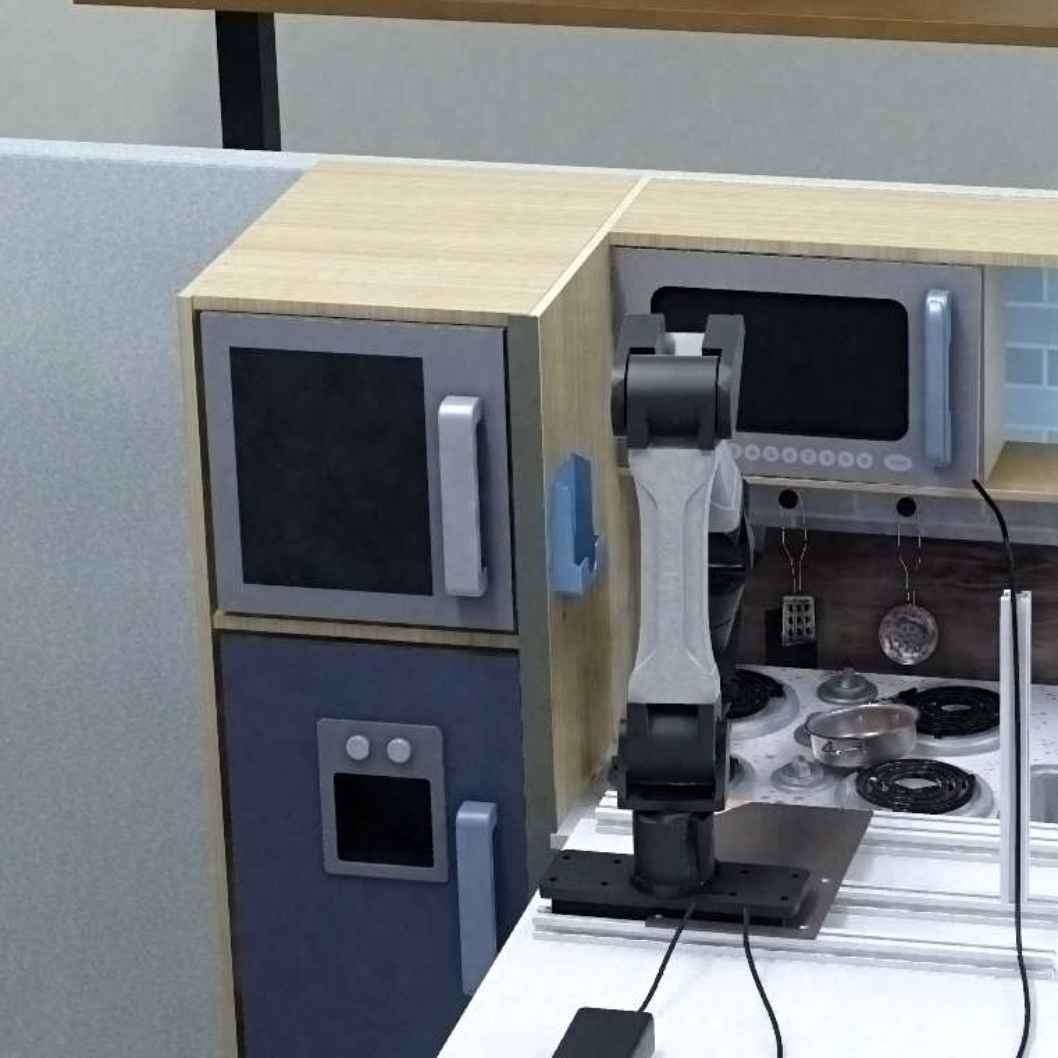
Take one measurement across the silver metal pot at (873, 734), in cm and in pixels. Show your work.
Real size ≈ 9.0 cm
Edge pixels: (812, 745), (914, 722)
Size in pixels = √((914 − 812)² + (745 − 722)²) = 105 px
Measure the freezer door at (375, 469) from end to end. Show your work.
Real size ≈ 25.3 cm
Edge pixels: (209, 476), (510, 465)
Size in pixels = √((510 − 209)² + (476 − 465)²) = 301 px
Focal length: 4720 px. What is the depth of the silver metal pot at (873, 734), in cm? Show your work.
Distance = focal length × real size / size in pixels = 4720 × 9.0 / 105 = 404.6 cm
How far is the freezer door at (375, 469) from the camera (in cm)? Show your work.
Distance = focal length × real size / size in pixels = 4720 × 25.3 / 301 = 396.7 cm
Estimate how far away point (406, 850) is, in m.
3.957
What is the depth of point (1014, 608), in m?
3.509
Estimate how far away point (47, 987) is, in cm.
458.7
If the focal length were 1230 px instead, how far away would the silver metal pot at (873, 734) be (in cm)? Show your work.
Distance = focal length × real size / size in pixels = 1230 × 9.0 / 105 = 105.4 cm
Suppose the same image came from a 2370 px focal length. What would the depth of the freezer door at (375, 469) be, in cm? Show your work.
Distance = focal length × real size / size in pixels = 2370 × 25.3 / 301 = 199.2 cm
